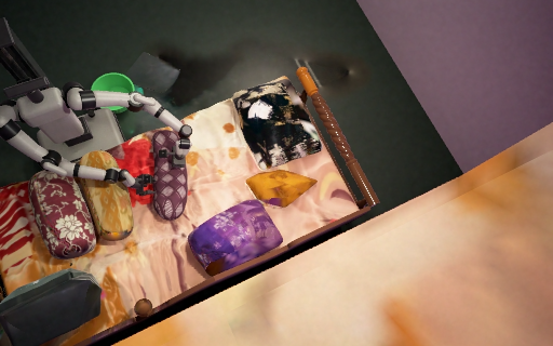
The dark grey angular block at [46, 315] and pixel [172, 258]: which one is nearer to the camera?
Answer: the dark grey angular block at [46, 315]
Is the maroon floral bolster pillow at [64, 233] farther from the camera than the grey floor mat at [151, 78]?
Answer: no
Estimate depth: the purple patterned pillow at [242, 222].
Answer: ~2.26 m
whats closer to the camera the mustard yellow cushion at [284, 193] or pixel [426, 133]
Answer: the mustard yellow cushion at [284, 193]
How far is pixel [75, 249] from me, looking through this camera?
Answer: ~2.09 m
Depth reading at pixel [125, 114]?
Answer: ~2.95 m
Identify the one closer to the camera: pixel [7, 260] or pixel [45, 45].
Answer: pixel [7, 260]
